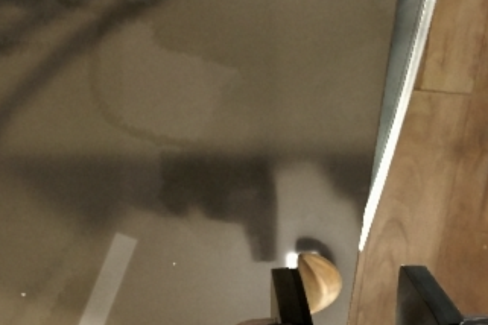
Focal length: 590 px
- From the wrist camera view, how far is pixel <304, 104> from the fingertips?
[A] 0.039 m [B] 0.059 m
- B
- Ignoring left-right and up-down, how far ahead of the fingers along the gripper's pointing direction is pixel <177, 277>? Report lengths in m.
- 0.025 m
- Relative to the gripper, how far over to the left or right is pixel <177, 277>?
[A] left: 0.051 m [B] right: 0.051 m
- A
